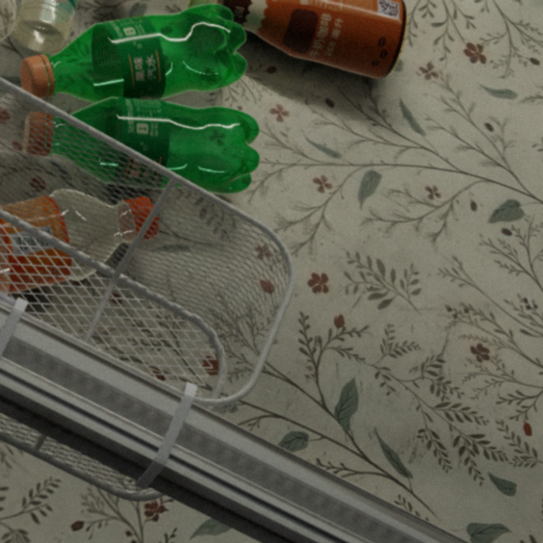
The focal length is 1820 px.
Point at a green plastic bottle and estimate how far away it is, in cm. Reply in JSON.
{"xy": [166, 45], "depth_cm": 126.6}
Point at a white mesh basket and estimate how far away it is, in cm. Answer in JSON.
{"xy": [16, 442], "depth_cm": 81.1}
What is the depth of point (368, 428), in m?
1.264
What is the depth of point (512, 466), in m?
1.286
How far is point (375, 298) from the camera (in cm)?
130.7
